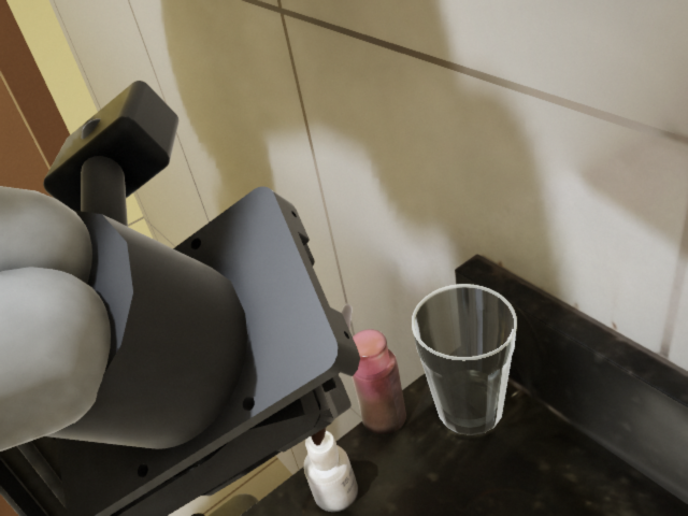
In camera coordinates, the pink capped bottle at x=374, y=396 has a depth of 463 mm.
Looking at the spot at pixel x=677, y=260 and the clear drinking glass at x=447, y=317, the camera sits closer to the spot at pixel x=677, y=260.
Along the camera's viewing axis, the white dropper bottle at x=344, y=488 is 441 mm out.
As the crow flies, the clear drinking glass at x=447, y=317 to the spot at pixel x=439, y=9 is 202 mm.
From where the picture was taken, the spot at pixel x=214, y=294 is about 189 mm away.
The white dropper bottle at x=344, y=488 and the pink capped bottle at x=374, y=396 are 63 mm apart.
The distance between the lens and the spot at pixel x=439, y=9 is 403 mm.
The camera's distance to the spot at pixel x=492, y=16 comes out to 373 mm.
